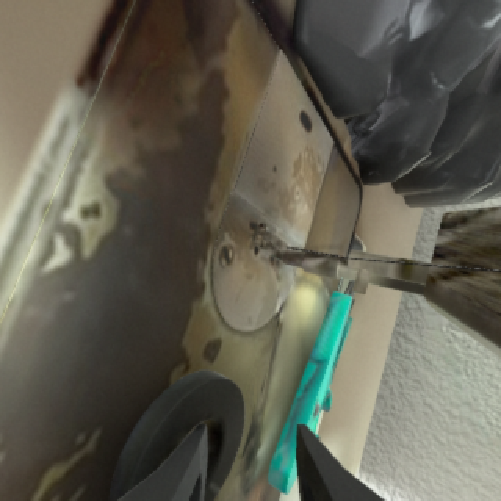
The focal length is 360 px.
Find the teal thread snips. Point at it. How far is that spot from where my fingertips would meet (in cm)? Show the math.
Where the fingertips would meet: at (251, 439), depth ≈ 12.4 cm
Teal thread snips: at (318, 382), depth ≈ 19.3 cm
Ahead = object depth - fingertip depth = 19.3 - 12.4 = 6.9 cm
Right of the fingertips ≈ 3.6 cm
Down from the fingertips ≈ 0.6 cm
Straight-line distance = sqrt(ahead^2 + right^2 + down^2) = sqrt(6.9^2 + 3.6^2 + 0.6^2) = 7.8 cm
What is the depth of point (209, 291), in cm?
12.0
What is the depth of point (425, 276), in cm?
10.8
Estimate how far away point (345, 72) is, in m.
0.150
